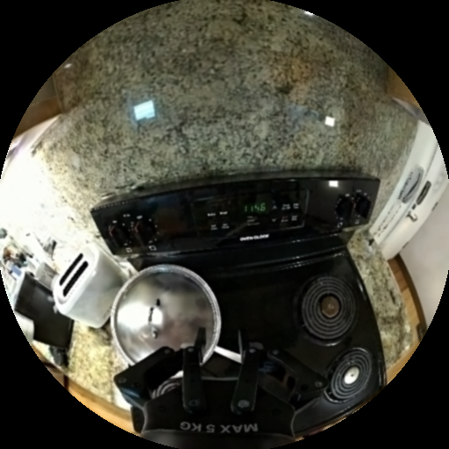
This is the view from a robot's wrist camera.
find the forward offset of the burner at 330,305 from the fingertips along the tool axis
(Unit: inches) Leave out the unit.
8
Lateral offset, tool tip to the stove knob at 145,231 in inches? Leave out the unit. Count right as positive.
-6
Camera-to-stove knob at 145,231 range in inches? Leave out the unit.
12
From where this photo was taken, how far away is the drip pan at 304,331 in inches? Leave out the unit.
12
Which direction, left or right, aligns the end effector with the burner at 330,305?
right
how far do I still have to push forward to be even with the stove control panel at 242,224
(Unit: inches) Leave out the unit.
6
Tell me which way, left or right, the TCP should go for the pan lid at 143,318.
left
To get my fingers lined up with the drip pan at 304,331, which way and how far do I move sideways in inches? Leave out the unit. Positive means right.
+8
